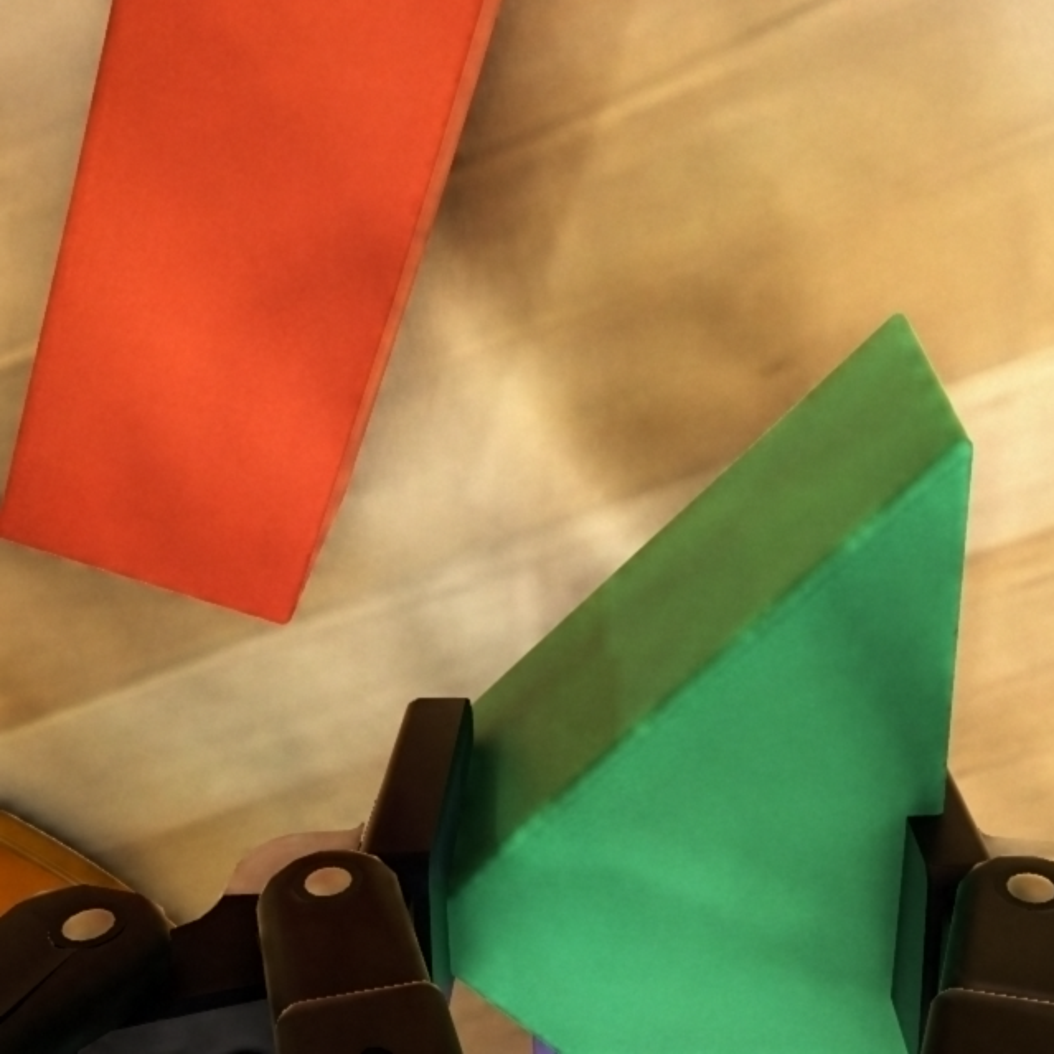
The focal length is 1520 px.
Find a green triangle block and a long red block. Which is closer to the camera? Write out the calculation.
Green triangle block: pixel (761, 820), depth ≈ 14.4 cm
Long red block: pixel (215, 335), depth ≈ 17.2 cm
Compare the depths: 14.4 < 17.2
Closer: green triangle block
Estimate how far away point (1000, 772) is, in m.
0.24
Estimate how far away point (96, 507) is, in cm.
18.1
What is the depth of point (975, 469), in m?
0.22
